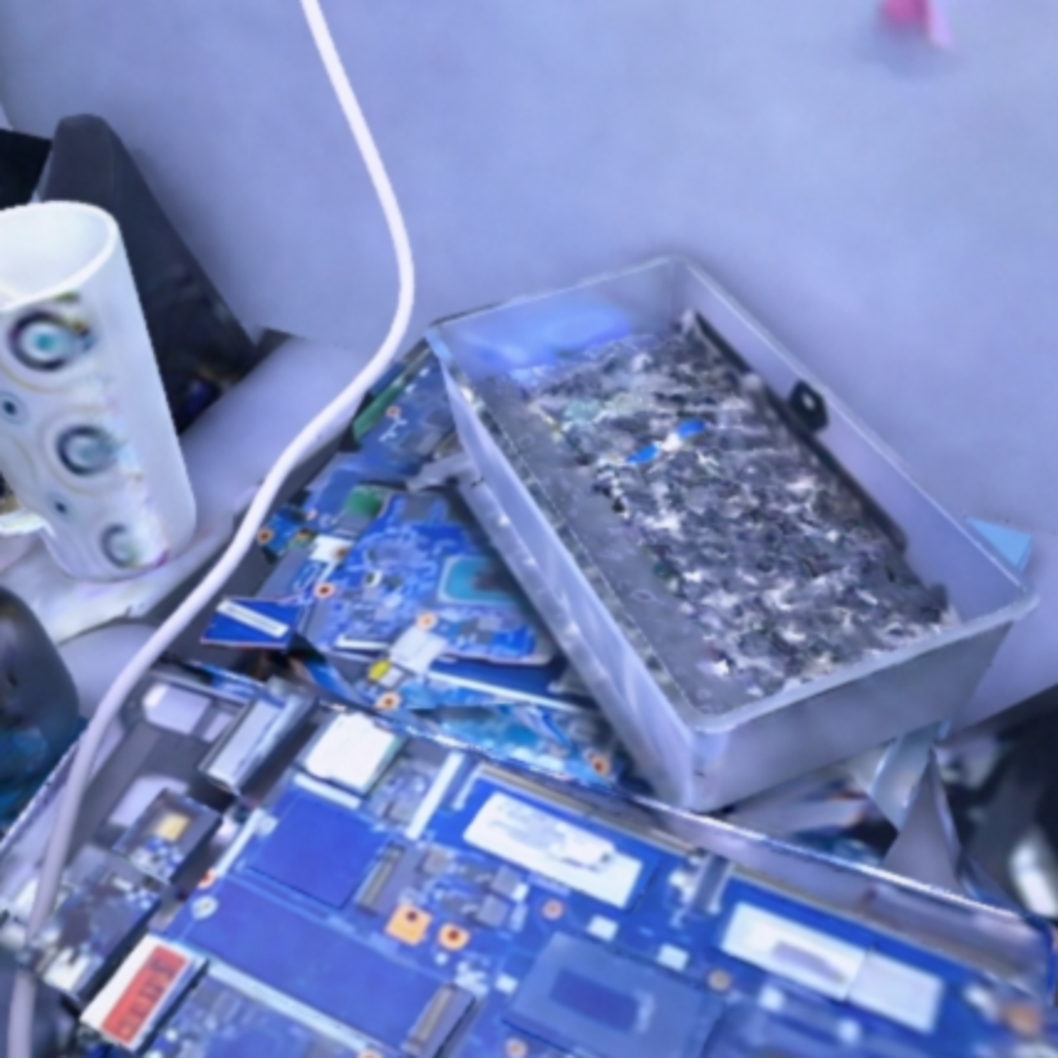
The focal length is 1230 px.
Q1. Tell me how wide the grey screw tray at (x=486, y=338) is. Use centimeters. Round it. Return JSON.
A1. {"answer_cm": 12}

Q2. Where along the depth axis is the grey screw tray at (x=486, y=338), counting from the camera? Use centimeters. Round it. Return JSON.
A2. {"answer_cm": 49}

